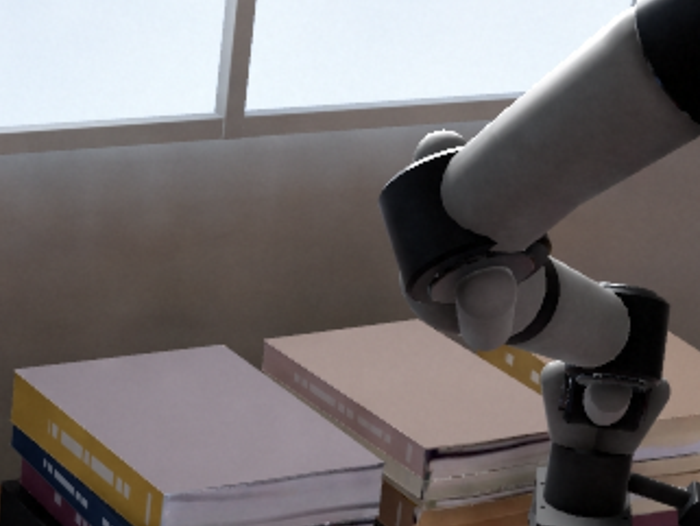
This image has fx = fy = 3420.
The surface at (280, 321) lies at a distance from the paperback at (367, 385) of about 0.42 meters.
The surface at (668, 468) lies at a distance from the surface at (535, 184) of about 0.63 meters.
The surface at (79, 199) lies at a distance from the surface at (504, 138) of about 0.89 meters.
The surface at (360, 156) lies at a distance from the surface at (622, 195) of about 0.28 meters.
